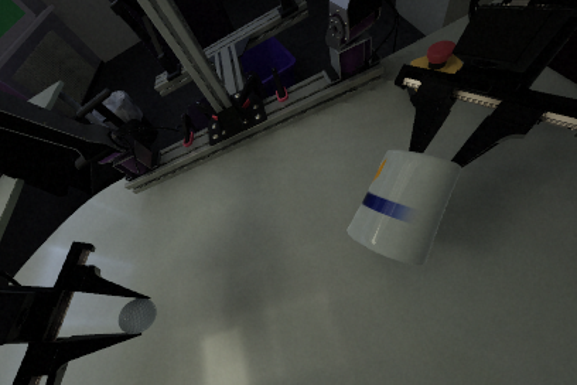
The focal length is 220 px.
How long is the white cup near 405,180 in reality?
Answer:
about 98 mm
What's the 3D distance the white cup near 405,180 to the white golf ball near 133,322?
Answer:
about 345 mm
